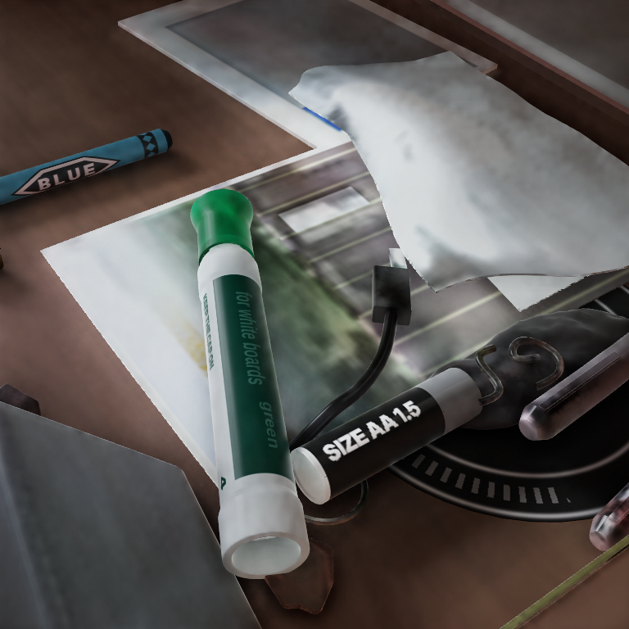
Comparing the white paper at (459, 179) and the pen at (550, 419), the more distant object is the white paper.
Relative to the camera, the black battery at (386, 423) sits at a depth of 209 millimetres.
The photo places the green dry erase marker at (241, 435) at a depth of 198 millimetres.
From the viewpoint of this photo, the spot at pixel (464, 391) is 219 millimetres away.
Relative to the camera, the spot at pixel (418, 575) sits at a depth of 198 millimetres.
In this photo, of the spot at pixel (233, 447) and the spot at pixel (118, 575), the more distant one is the spot at pixel (233, 447).
